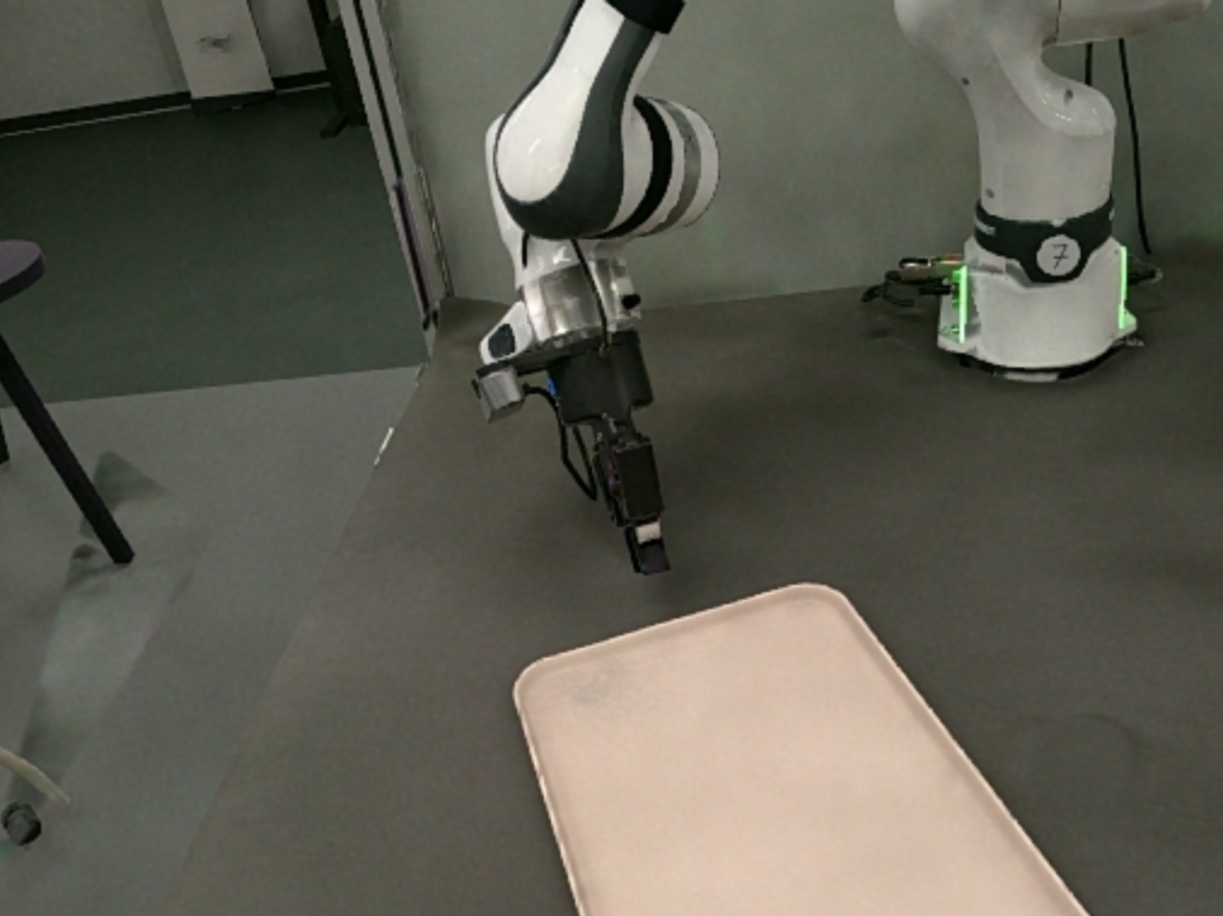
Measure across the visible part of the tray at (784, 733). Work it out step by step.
Physical span ~ 26.7 cm
Opposite edges: (575, 903), (983, 780)
Span in pixels = sqrt((983 - 575)**2 + (903 - 780)**2) = 426 px
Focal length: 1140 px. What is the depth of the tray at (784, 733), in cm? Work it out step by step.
Depth = focal length * physical span / span in pixels = 1140 * 26.7 / 426 = 71.5 cm
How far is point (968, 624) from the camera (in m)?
0.848
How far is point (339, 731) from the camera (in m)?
0.880
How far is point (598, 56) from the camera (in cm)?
70.2
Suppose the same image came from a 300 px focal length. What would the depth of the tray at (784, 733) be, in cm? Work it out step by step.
Depth = focal length * physical span / span in pixels = 300 * 26.7 / 426 = 18.8 cm
